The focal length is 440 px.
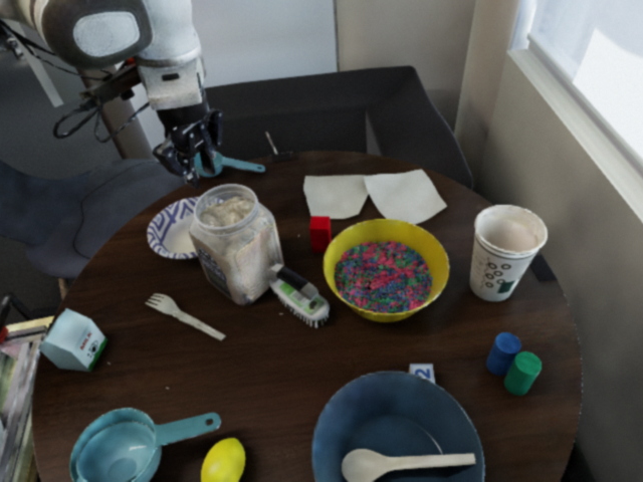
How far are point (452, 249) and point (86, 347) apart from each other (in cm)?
55.9

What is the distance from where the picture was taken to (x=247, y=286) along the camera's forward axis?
0.642 m

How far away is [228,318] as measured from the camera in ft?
2.161

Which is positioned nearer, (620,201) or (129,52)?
(129,52)

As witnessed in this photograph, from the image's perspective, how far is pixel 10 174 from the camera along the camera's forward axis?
1.816 metres

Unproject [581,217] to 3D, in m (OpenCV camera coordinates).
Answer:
(0.718, -0.065, 1.230)

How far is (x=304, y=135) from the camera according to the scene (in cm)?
177.5

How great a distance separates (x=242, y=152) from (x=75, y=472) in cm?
147.3

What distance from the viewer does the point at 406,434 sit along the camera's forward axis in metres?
0.524

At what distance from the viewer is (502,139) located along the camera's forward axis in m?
1.692

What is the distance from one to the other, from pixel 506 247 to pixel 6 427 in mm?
902

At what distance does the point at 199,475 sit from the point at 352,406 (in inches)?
7.62

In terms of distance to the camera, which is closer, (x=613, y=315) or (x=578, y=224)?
(x=613, y=315)

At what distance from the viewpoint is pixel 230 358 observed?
2.012 ft

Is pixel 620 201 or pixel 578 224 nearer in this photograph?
pixel 620 201

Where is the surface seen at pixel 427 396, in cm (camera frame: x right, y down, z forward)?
(12.2, 17.8, 51.0)

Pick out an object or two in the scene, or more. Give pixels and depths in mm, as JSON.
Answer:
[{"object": "large teal measuring cup", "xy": [194, 430], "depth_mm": 497}, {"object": "yellow lemon", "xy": [218, 461], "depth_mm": 480}, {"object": "light blue house shaped carton", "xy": [83, 343], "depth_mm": 596}, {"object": "small colorful pellets", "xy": [355, 294], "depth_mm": 622}, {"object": "light spoon", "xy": [355, 466], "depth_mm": 503}, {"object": "white printed paper cup", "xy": [500, 250], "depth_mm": 552}]

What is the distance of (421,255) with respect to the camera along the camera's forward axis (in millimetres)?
673
